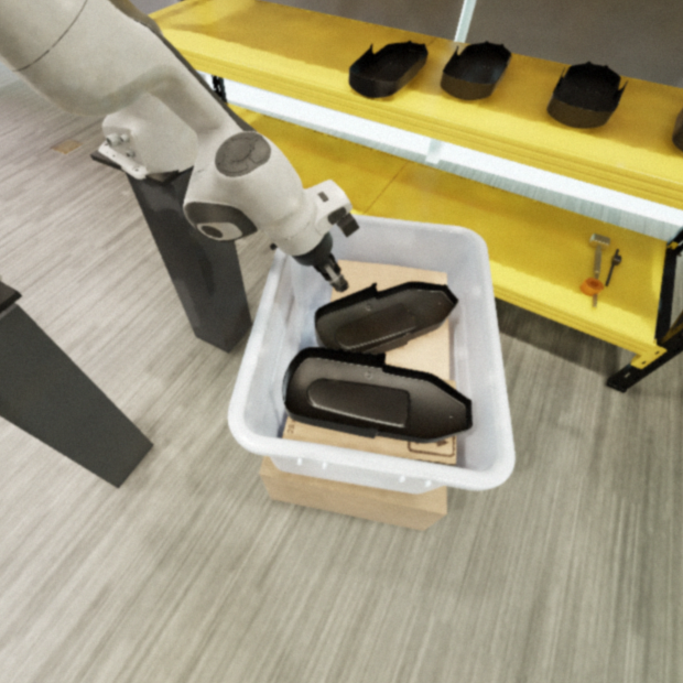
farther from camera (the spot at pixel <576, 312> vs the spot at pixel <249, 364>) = the spot at pixel <576, 312>
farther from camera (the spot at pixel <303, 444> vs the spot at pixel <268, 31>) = the spot at pixel <268, 31>
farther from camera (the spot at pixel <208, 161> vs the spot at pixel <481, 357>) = the spot at pixel <481, 357>
